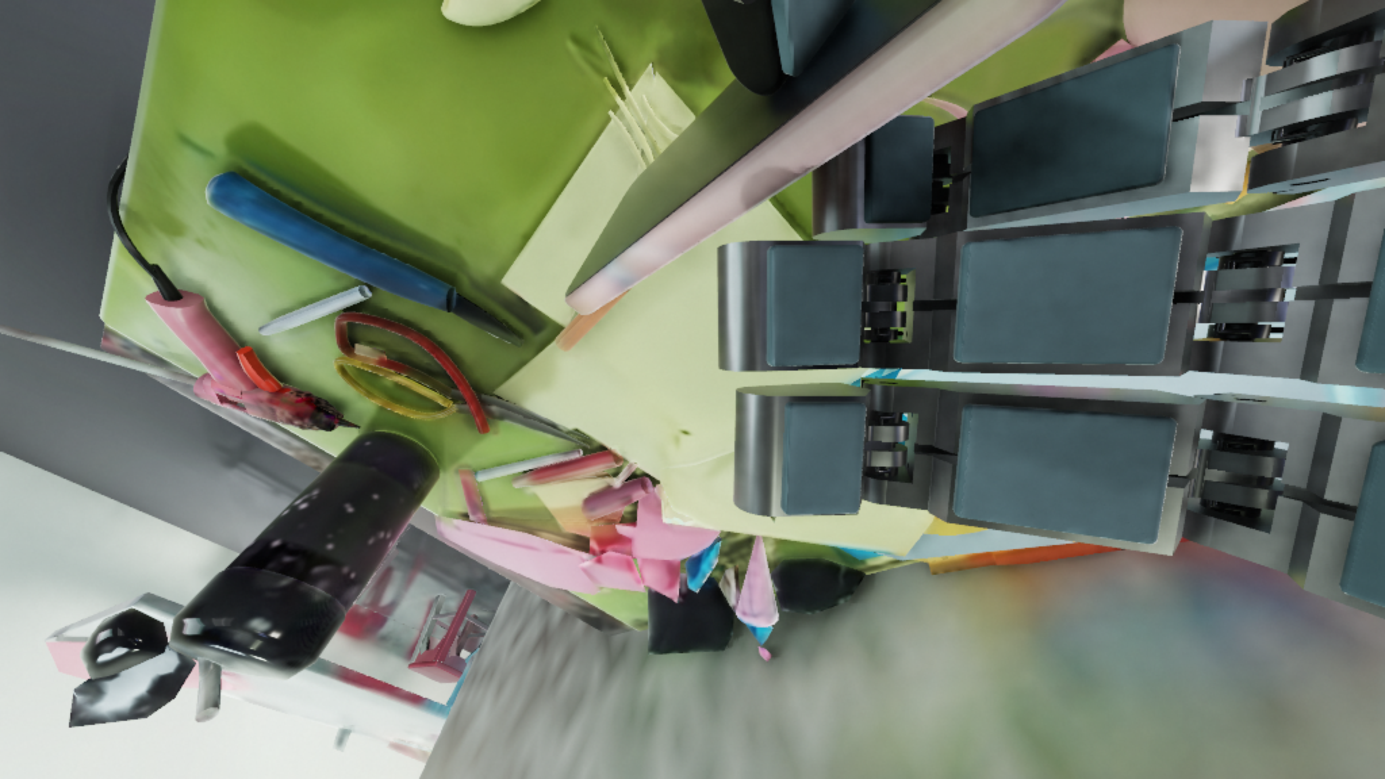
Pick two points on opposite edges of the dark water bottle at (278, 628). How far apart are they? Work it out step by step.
Physical span ≈ 8.6 cm
Edges: (231, 563), (306, 667)
Span in the image = √((306 - 231)² + (667 - 563)²) = 128 px
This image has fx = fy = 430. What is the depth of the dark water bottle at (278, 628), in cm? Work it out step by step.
Distance = focal length × physical span / span in the image = 430 × 8.6 / 128 = 28.9 cm
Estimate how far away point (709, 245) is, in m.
0.244
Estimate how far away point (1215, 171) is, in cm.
7.4
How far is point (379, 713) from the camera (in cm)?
121.0
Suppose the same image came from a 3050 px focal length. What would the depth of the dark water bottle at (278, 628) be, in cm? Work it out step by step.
Distance = focal length × physical span / span in the image = 3050 × 8.6 / 128 = 204.9 cm
